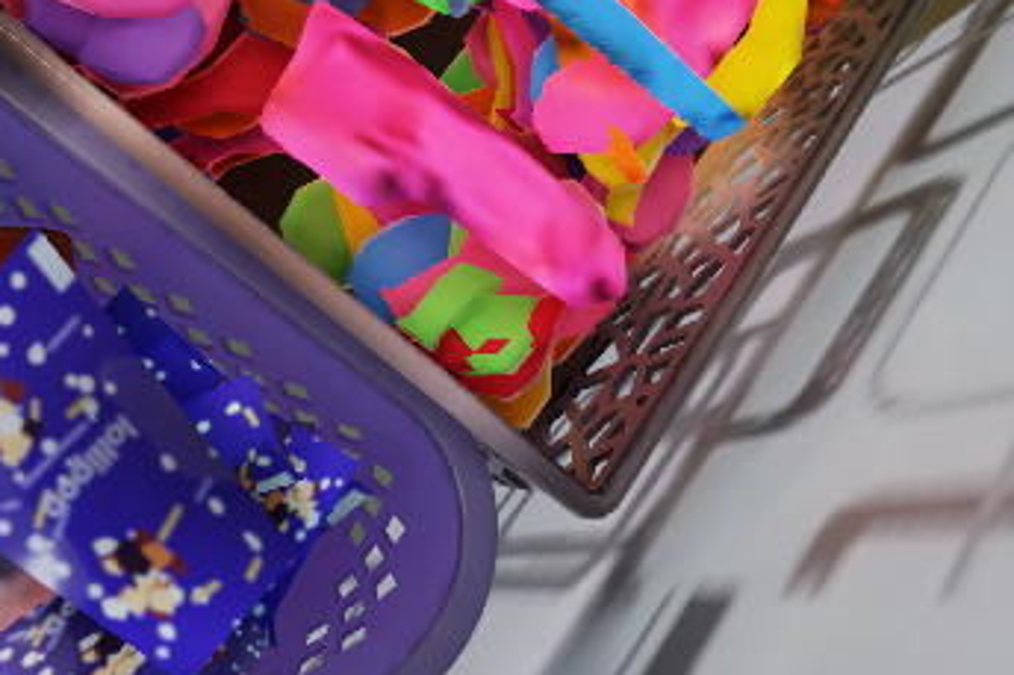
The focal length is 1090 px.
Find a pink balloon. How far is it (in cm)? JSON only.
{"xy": [352, 119], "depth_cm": 21.9}
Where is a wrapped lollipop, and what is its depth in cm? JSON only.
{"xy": [107, 470], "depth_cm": 16.0}
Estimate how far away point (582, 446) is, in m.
0.235
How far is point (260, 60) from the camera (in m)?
0.236
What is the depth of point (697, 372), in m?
0.227
